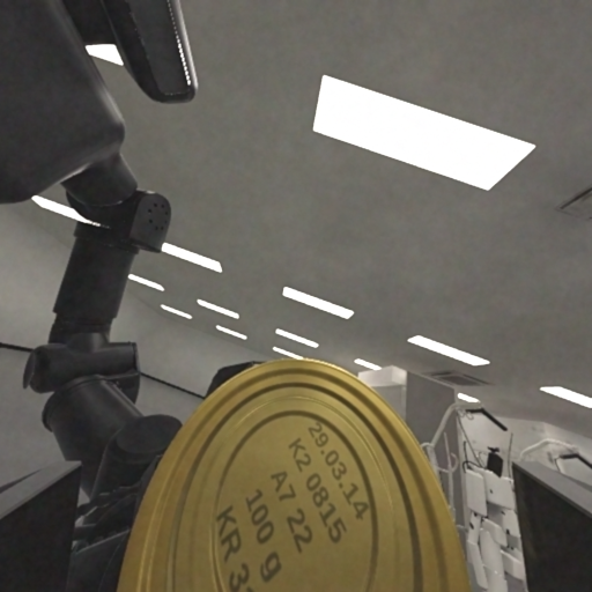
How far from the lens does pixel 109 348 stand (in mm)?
351

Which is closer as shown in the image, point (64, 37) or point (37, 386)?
point (64, 37)

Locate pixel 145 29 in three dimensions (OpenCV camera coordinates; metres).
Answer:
(-0.167, -0.295, 0.209)

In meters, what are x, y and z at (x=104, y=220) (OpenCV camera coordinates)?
(-0.355, -0.140, 0.350)

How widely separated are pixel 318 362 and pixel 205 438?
4.1 centimetres

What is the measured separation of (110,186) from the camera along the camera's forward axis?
0.305m

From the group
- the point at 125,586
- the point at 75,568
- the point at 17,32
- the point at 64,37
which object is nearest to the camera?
the point at 125,586

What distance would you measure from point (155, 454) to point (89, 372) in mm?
246

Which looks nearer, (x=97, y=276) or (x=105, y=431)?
(x=105, y=431)

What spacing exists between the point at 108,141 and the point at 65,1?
116 millimetres

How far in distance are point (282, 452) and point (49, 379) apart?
44.2 centimetres

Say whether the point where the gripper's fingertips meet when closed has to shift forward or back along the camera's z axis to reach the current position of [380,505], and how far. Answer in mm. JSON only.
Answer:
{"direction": "back", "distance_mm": 21}

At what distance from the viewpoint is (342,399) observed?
2.41 inches

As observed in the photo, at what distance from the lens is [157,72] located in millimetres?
236

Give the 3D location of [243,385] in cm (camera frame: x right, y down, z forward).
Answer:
(-1.8, 3.0, 6.4)

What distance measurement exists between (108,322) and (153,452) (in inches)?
11.87

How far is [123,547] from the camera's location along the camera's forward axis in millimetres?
104

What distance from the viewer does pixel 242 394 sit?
62 mm

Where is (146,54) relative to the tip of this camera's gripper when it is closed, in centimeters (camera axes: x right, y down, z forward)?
(-17.6, -33.9, 15.6)

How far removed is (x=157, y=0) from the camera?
200 millimetres

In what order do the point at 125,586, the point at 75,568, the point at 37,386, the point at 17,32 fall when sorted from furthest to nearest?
the point at 37,386
the point at 17,32
the point at 75,568
the point at 125,586

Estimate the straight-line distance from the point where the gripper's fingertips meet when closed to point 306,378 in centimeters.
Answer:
2.7

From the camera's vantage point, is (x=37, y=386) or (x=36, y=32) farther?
(x=37, y=386)

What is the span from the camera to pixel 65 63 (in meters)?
0.205

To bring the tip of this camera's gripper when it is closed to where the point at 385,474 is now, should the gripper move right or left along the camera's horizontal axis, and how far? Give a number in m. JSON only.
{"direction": "right", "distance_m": 0.023}

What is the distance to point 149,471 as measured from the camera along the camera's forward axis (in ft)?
0.344

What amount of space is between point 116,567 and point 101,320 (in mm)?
383
